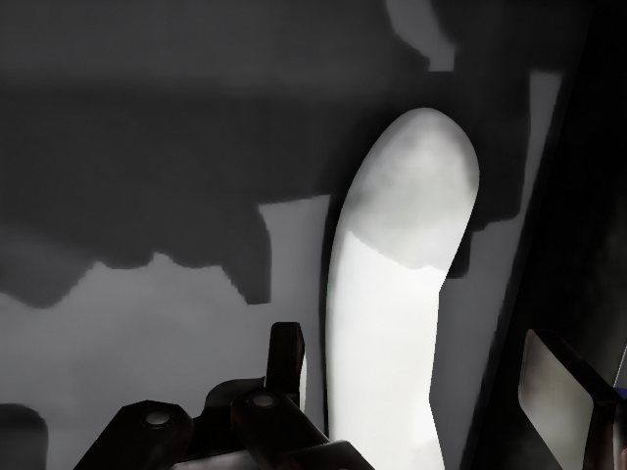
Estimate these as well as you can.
**Question:** The spot at pixel (x=451, y=54): left or right of the hand?
**Answer:** right

**Question:** The spot at pixel (x=558, y=131): left or right of the hand?
**Answer:** right

**Question:** The spot at pixel (x=76, y=111): left or right of the hand?
**Answer:** left

